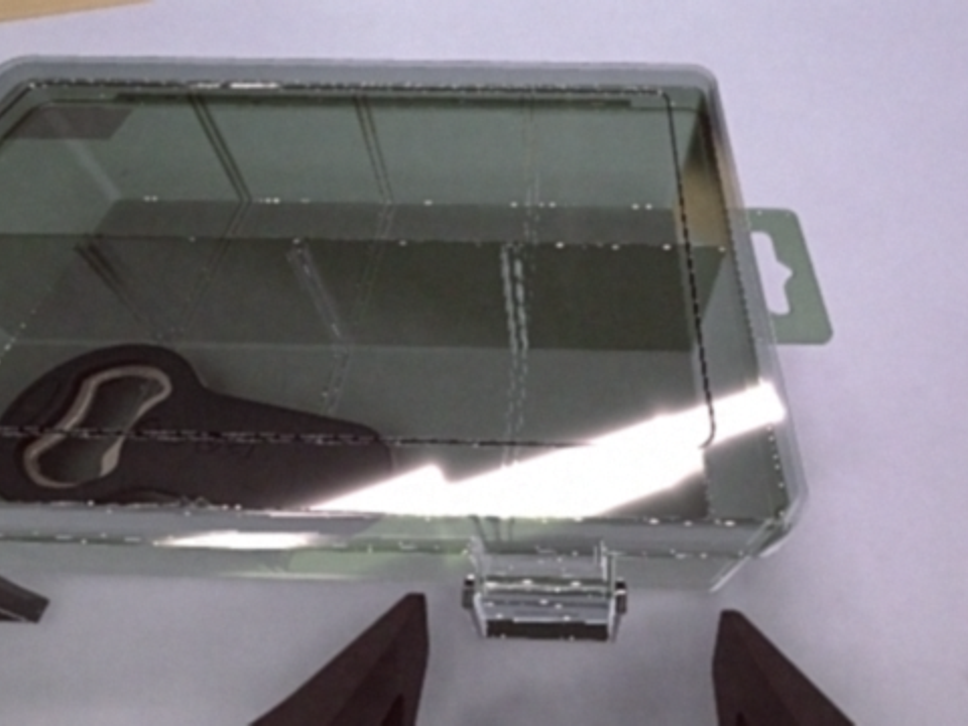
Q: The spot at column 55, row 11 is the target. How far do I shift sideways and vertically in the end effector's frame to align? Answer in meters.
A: Left by 0.294 m, then up by 0.137 m.
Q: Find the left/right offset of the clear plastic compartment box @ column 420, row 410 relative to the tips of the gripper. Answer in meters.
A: Left by 0.025 m.
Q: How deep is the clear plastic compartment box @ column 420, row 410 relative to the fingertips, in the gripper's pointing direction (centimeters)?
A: 1.1 cm.
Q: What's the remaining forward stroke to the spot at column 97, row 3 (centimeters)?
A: 30.4 cm.
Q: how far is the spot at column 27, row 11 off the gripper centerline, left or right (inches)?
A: Left by 12.2 in.
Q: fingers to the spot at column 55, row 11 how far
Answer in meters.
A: 0.438 m.
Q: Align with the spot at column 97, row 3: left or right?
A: Left.
